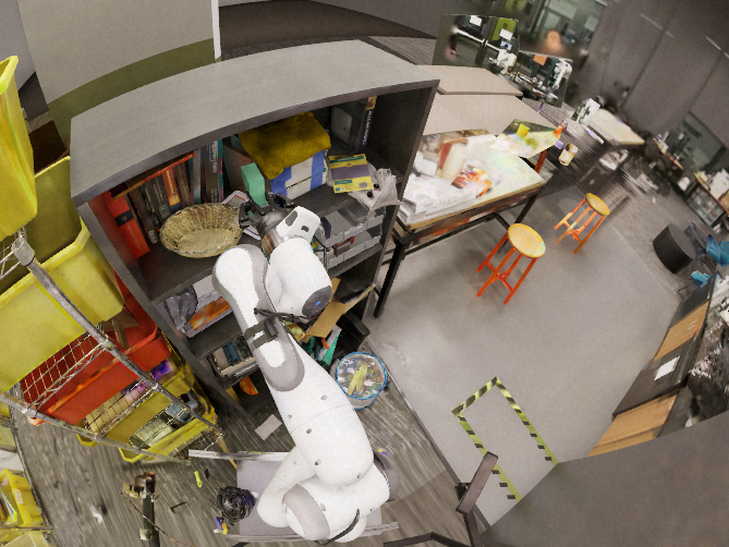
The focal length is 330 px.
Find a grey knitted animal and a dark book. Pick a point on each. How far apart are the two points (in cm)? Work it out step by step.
Grey knitted animal: at (374, 197), depth ≈ 98.3 cm
Dark book: at (152, 233), depth ≈ 71.7 cm
Offset in the image plane ≈ 59.4 cm
Depth offset = 98.3 − 71.7 = 26.6 cm
Distance = √(offset in the image plane² + depth offset²) = √(59.4² + 26.6²) = 65.1 cm
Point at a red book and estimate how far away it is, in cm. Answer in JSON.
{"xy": [120, 214], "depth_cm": 59.1}
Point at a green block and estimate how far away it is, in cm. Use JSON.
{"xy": [252, 174], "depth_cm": 69.8}
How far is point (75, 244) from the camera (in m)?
0.435
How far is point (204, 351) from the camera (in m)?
0.997
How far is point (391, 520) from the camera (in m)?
1.646
